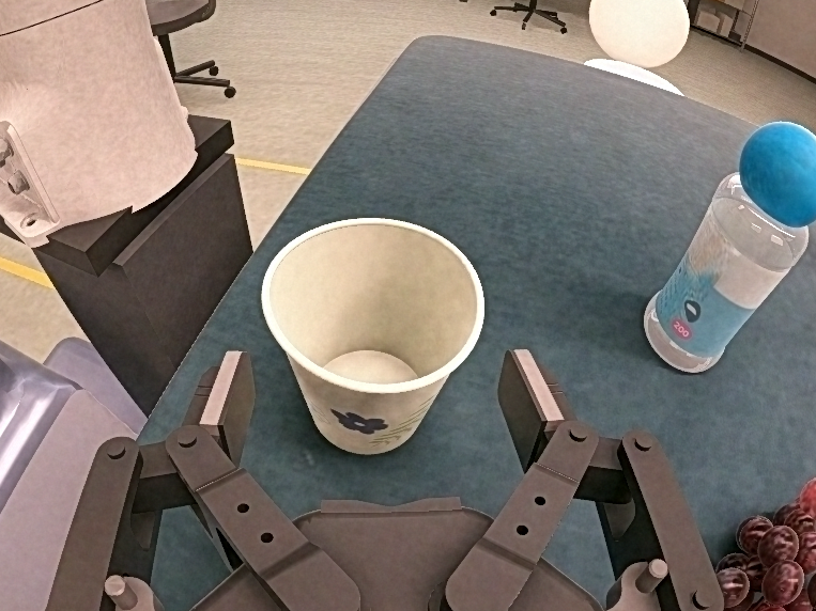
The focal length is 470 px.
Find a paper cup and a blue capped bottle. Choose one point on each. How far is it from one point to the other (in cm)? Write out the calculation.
Paper cup: pixel (366, 339), depth ~ 22.6 cm
Blue capped bottle: pixel (701, 295), depth ~ 19.2 cm
Gap in the image plane ~ 17.1 cm
Depth gap = 22.6 - 19.2 = 3.4 cm
Straight-line distance = sqrt(gap in the image plane**2 + depth gap**2) = sqrt(17.1**2 + 3.4**2) = 17.4 cm
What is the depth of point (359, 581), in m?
0.077
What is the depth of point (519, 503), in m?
0.086
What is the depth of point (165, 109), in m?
0.291
